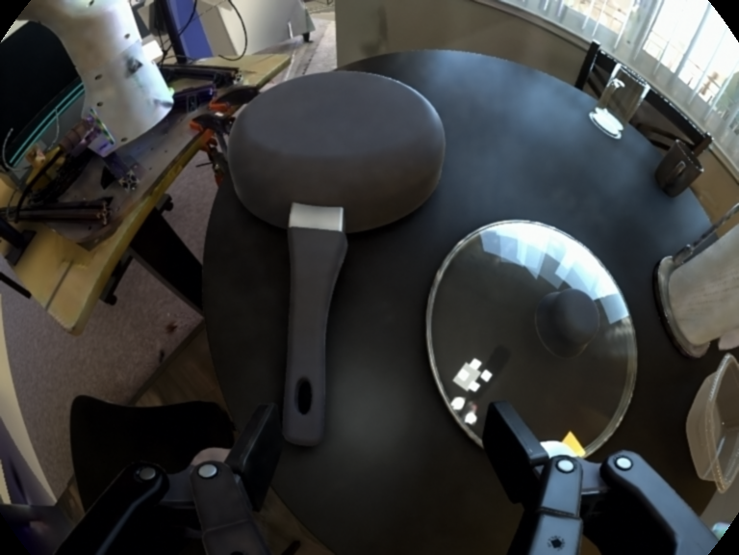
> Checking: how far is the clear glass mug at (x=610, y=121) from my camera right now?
That's 44.9 cm.
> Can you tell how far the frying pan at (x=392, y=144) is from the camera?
Somewhere near 25.6 cm.
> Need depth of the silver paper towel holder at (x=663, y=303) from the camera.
Roughly 27.5 cm.
